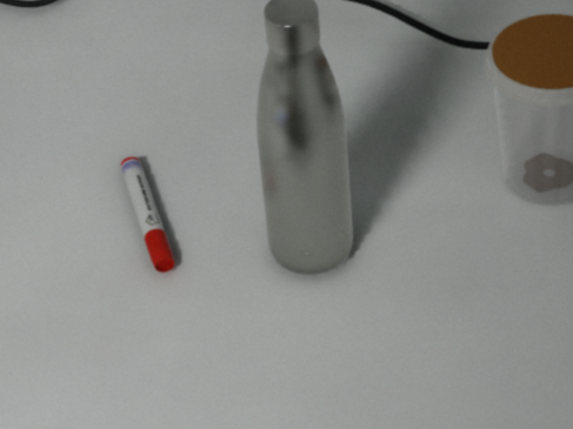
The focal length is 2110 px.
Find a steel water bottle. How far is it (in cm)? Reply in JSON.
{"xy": [307, 200], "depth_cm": 165.2}
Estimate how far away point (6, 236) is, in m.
1.790
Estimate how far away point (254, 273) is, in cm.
172.3
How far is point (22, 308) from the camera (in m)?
1.725
